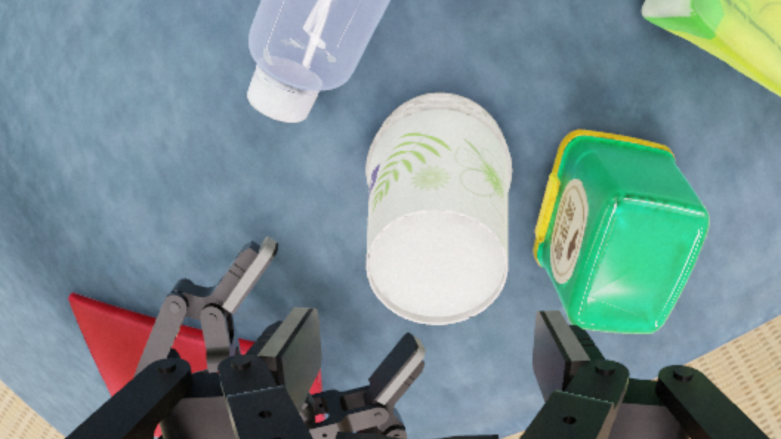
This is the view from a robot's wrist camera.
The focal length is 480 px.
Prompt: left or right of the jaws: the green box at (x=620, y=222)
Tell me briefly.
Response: Right.

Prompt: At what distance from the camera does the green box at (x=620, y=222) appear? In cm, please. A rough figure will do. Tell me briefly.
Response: 20 centimeters from the camera.

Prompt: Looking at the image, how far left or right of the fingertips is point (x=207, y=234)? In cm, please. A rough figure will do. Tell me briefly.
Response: It's 15 centimeters left.

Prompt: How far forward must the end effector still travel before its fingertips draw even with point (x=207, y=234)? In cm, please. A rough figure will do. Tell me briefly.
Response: Point (x=207, y=234): 14 centimeters.

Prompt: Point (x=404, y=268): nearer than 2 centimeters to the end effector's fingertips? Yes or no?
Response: No

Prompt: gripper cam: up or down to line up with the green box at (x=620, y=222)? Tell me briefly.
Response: Looks like up.

